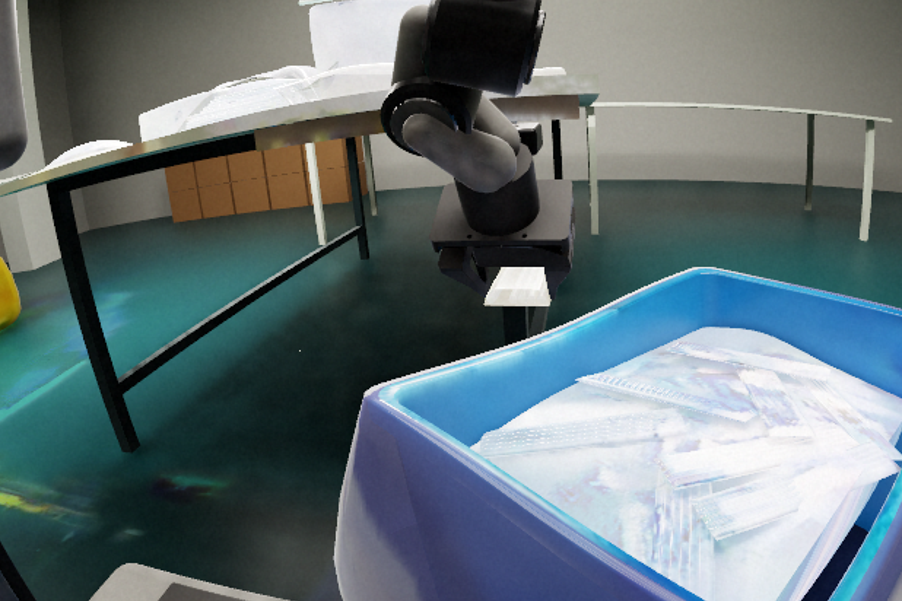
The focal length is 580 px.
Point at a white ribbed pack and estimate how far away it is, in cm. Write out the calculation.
Location: (515, 444)
Edges: (480, 446), (682, 420)
Apparent size = √((682 − 480)² + (446 − 420)²) = 204 px
Actual size ≈ 22.0 cm
Distance from the camera = focal length × actual size ÷ apparent size = 580 × 22.0 ÷ 204 = 62.5 cm
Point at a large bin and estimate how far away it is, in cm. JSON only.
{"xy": [426, 568], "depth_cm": 45.3}
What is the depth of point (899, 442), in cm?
65.7
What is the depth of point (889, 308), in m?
0.654
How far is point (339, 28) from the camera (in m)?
0.716
